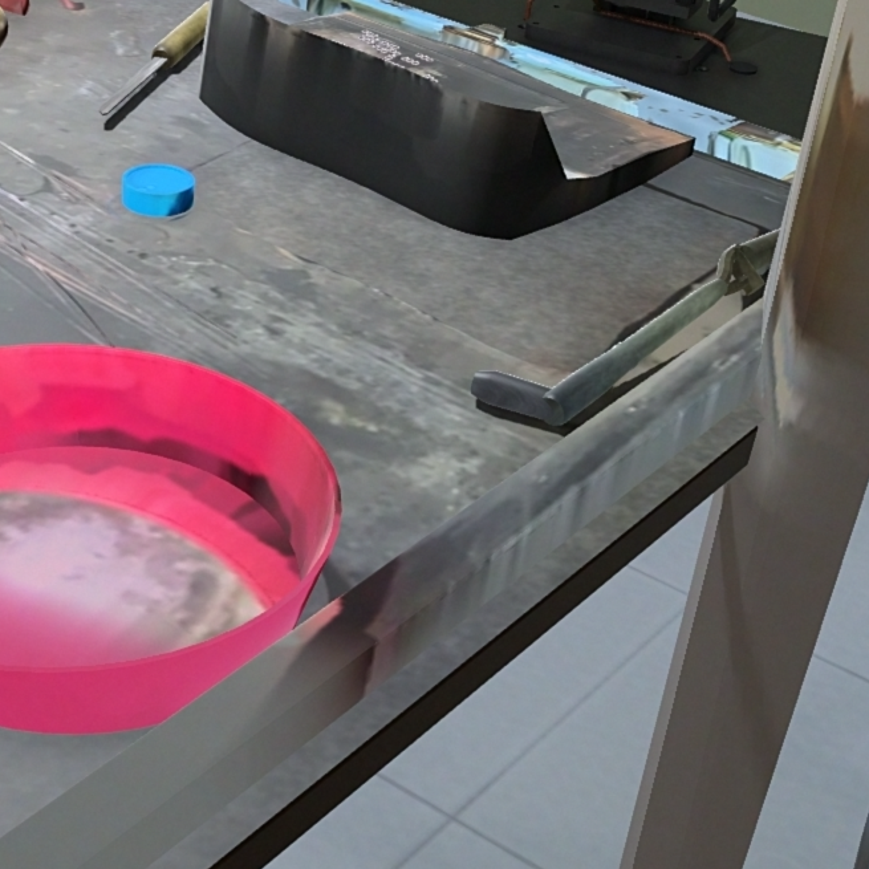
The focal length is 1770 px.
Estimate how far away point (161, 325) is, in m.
0.67
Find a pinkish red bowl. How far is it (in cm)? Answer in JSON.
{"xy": [118, 502], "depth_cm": 56.4}
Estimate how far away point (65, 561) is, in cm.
53.7
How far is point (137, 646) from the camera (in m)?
0.51
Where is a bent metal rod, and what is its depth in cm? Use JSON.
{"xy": [625, 354], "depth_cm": 65.0}
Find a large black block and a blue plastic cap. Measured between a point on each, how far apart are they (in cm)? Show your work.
Large black block: at (516, 163), depth ~ 73.6 cm
Blue plastic cap: at (150, 183), depth ~ 75.1 cm
Offset across the image ~ 15.4 cm
Depth offset = 75.1 - 73.6 = 1.5 cm
Straight-line distance = sqrt(offset across the image**2 + depth offset**2) = sqrt(15.4**2 + 1.5**2) = 15.5 cm
